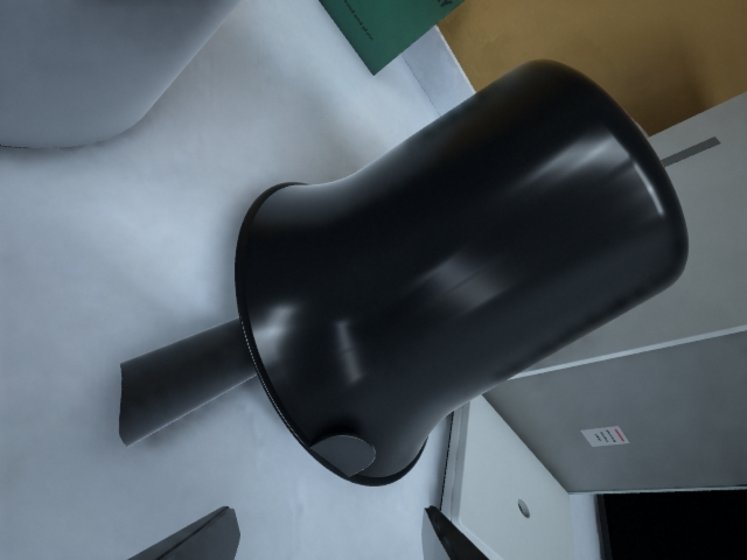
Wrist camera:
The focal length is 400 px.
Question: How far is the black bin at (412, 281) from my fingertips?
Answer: 8.9 cm

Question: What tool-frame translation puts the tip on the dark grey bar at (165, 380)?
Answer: 5.8 cm to the left, 0.6 cm up, 4.3 cm forward

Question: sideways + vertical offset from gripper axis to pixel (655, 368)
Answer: 18.2 cm to the right, 6.4 cm down

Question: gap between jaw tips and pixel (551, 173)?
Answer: 13.3 cm

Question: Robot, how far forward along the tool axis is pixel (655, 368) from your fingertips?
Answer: 13.5 cm

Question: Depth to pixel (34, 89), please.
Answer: 12.1 cm

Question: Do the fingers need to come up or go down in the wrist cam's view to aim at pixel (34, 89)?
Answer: up

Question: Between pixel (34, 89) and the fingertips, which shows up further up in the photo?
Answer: pixel (34, 89)

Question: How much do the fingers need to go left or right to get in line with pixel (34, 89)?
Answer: 9.1 cm to the left

